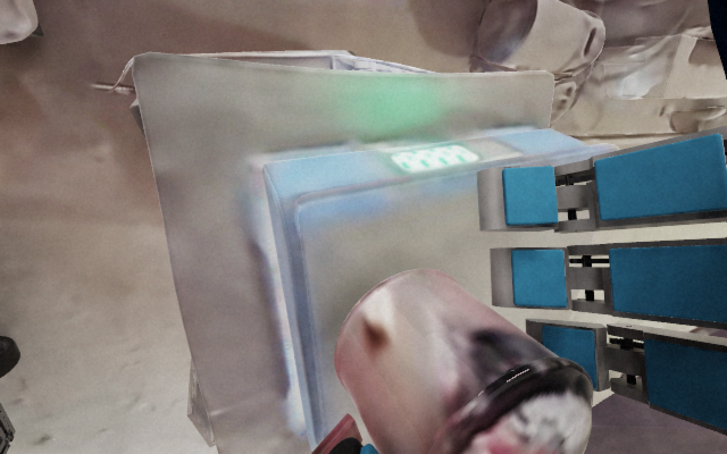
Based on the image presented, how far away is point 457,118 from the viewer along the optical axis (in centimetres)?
22.8

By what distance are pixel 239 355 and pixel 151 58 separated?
0.19 meters

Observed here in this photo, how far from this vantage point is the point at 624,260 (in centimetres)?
11.1

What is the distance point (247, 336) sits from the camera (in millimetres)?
227

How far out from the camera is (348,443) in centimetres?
10.4

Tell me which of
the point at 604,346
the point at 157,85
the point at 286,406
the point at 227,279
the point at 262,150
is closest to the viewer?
the point at 604,346

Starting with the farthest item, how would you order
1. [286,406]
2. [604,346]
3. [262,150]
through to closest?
1. [286,406]
2. [262,150]
3. [604,346]

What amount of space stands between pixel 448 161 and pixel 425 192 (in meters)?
0.04

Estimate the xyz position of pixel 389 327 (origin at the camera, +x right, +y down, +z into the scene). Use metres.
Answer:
(0.010, 0.040, 0.127)

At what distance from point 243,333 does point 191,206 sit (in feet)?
0.32

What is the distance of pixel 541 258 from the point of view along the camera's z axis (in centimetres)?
12.5

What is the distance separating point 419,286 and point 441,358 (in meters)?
0.04

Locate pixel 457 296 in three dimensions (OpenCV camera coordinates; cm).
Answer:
(3.9, 2.9, 13.4)

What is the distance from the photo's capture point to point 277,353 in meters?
0.24

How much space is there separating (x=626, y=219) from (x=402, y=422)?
0.10 metres

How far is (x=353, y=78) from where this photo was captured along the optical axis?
18.8 cm

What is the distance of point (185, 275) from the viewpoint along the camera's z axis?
7.58 inches

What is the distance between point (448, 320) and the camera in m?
0.12

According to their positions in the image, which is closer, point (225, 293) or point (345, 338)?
point (345, 338)

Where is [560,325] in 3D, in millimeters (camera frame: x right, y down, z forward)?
(84, 42, 136)

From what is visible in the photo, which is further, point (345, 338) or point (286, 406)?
point (286, 406)

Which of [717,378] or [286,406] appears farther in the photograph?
[286,406]

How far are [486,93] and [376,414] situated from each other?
0.708ft
